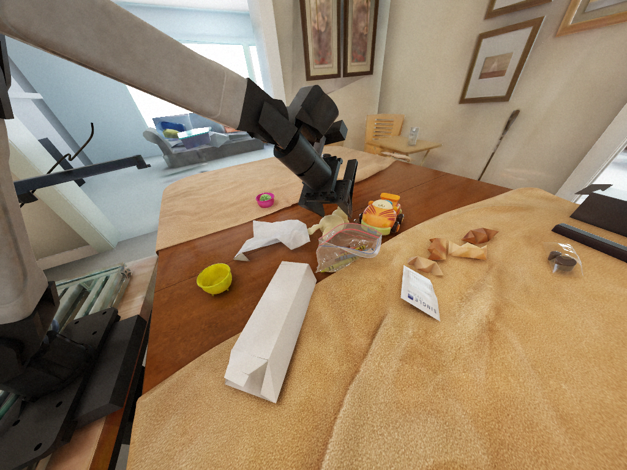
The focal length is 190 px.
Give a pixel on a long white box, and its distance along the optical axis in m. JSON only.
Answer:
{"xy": [291, 282], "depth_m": 0.315}

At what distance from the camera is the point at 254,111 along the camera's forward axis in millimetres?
233

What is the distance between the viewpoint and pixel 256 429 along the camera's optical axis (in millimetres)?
199

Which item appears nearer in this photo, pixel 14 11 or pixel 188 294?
pixel 14 11

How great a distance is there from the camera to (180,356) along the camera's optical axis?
27.4cm

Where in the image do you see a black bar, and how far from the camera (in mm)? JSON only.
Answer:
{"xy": [611, 250], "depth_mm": 348}

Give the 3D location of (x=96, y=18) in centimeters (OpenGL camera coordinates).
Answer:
(-17.2, 17.2, -14.7)

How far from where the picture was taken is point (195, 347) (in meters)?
0.283

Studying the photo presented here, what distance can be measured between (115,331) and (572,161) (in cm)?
236.5

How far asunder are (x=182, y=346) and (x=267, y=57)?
2139mm

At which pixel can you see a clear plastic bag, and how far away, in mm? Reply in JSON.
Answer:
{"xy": [345, 233], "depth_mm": 397}

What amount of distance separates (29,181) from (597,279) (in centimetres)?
118.6

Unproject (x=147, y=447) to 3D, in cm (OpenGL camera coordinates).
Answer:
(-17.9, -22.9, -20.0)

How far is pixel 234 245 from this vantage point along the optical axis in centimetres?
47.3

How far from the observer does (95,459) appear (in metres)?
0.232

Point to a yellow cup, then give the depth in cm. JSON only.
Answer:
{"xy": [212, 281], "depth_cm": 37.7}

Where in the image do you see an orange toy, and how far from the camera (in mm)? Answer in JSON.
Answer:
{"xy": [390, 211], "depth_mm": 441}

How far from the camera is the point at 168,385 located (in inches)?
9.59

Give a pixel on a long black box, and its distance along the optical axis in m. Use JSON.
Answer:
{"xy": [600, 209], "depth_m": 0.407}

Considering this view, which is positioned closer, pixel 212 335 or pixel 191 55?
pixel 191 55

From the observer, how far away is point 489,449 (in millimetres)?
180

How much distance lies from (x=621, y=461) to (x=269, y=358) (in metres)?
0.343

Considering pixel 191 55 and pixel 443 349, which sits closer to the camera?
pixel 191 55
